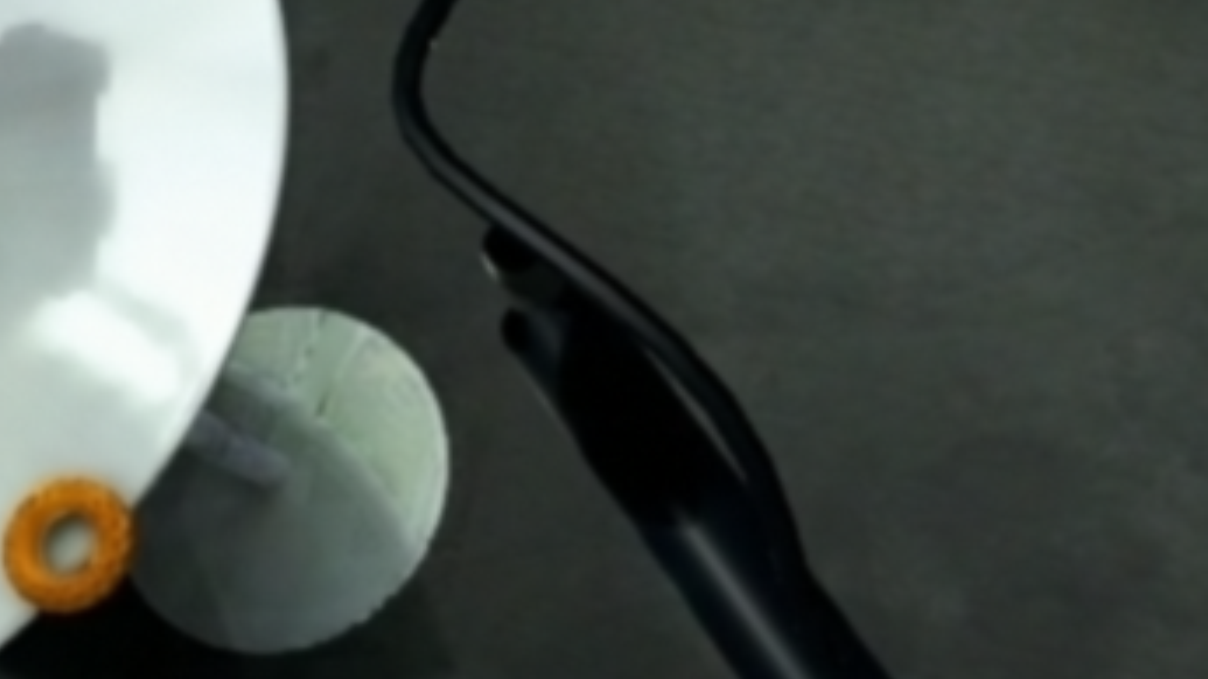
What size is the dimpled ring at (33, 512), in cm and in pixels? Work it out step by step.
Real size ≈ 8.5 cm
Edge pixels: (68, 480), (68, 612)
Apparent size = 612 − 480 = 132 px
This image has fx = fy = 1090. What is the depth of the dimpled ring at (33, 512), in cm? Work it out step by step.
Depth = focal length × real size / apparent size = 1090 × 8.5 / 132 = 70.2 cm
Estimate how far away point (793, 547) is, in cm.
15.0
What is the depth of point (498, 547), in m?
1.767
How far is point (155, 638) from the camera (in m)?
1.831
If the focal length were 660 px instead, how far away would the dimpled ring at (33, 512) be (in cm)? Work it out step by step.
Depth = focal length × real size / apparent size = 660 × 8.5 / 132 = 42.5 cm
